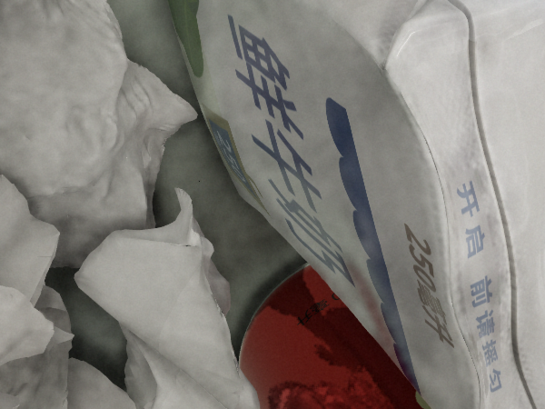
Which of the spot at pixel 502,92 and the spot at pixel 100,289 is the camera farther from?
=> The spot at pixel 100,289 is the more distant one.
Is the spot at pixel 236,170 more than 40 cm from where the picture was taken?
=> no
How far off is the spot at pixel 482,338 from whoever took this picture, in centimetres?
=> It's about 12.0 cm away.
